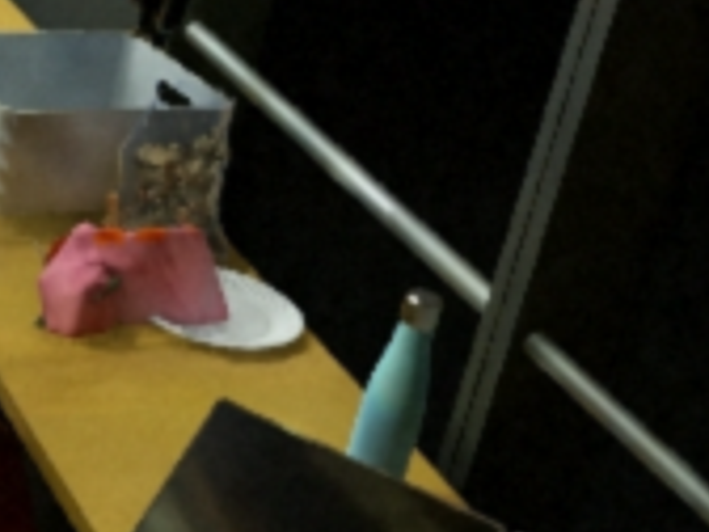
the white paper plate at [246, 327] or the light blue water bottle at [369, 441] farther away - the white paper plate
the surface at [23, 377] distance from lens - 2.10 metres
the surface at [314, 149] camera depth - 2.55 metres
